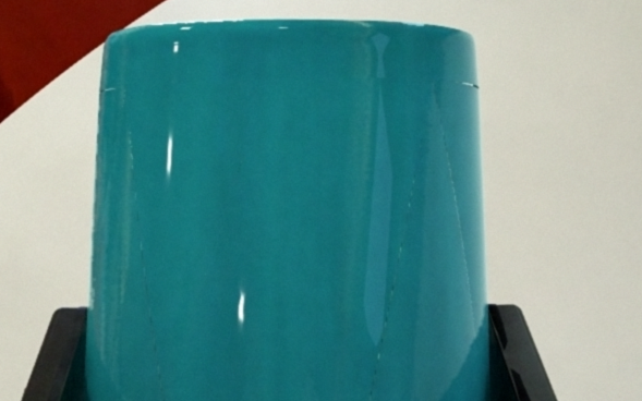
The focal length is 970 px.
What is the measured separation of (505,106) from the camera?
44.6cm

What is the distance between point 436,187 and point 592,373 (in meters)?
0.212

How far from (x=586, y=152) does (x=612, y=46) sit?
0.216 feet

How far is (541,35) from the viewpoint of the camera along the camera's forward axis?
1.541 feet

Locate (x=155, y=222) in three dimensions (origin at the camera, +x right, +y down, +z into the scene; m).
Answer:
(-0.024, 0.003, 0.138)

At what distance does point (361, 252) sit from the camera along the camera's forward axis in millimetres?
135

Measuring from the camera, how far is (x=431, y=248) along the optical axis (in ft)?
0.463

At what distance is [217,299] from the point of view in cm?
13.3

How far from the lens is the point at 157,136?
0.456 feet

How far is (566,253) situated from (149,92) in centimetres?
26.2

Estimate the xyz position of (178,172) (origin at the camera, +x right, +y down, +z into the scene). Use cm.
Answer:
(-2.0, -0.4, 13.6)

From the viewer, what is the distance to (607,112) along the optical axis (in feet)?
1.357

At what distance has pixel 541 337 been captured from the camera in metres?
0.350

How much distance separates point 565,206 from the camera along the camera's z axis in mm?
388

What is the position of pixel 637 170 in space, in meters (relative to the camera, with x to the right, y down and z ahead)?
(0.123, -0.012, 0.385)

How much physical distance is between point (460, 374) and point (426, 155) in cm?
3.4
